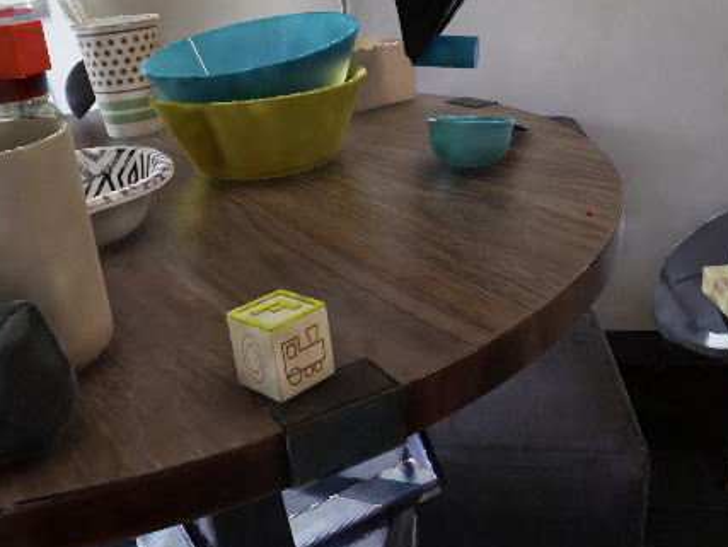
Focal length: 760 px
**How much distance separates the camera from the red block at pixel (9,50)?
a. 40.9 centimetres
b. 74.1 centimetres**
a. 40.9 centimetres

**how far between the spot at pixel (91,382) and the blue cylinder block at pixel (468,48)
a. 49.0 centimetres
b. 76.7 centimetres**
a. 49.0 centimetres

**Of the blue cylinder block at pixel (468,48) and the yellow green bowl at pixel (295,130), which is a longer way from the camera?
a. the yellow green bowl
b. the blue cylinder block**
b. the blue cylinder block

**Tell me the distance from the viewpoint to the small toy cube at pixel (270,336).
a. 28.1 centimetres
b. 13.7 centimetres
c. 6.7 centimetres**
a. 28.1 centimetres

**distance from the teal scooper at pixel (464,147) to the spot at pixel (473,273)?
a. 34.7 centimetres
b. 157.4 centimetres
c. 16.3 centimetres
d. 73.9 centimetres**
c. 16.3 centimetres

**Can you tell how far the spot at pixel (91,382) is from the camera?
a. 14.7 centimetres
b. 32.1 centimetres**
b. 32.1 centimetres

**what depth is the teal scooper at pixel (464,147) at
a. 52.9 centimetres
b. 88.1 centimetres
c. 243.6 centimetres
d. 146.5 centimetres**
a. 52.9 centimetres

